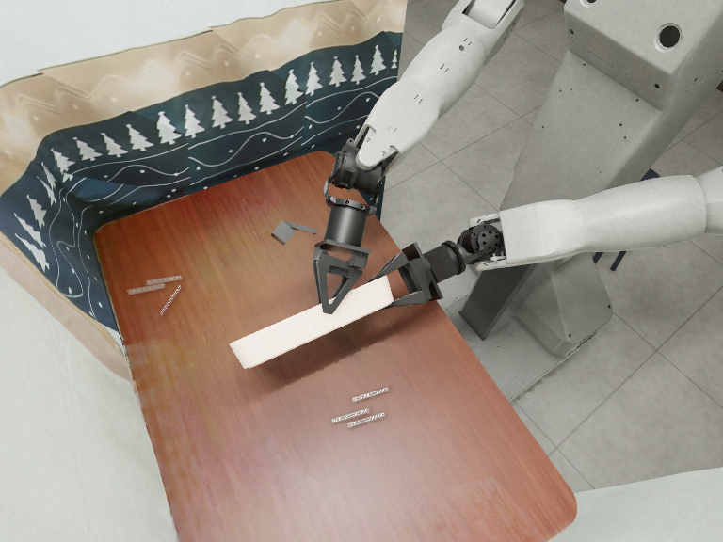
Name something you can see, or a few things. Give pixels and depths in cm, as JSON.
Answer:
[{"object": "long tray", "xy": [374, 300], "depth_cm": 66.2}]

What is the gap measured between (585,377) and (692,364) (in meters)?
0.437

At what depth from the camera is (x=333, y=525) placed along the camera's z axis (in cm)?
69.8

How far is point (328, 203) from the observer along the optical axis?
645 millimetres

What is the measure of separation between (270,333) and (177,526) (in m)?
0.361

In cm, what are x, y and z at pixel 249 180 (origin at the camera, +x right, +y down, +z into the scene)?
(-27.8, -22.7, 108.5)

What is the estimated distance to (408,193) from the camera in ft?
6.793

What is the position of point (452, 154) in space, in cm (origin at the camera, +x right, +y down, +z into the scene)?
(46.4, -59.4, 222.2)

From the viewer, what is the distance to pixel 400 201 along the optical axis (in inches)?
80.34

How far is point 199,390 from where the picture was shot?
0.803 meters

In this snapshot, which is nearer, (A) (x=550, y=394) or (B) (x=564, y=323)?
(B) (x=564, y=323)

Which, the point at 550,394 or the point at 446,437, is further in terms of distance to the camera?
the point at 550,394

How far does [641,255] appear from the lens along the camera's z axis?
192.8 centimetres

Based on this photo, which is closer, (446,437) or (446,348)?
(446,437)

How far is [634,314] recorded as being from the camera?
176.8cm

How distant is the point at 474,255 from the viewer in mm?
718

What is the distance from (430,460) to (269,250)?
54.3 centimetres

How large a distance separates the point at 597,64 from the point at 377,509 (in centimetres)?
77.9
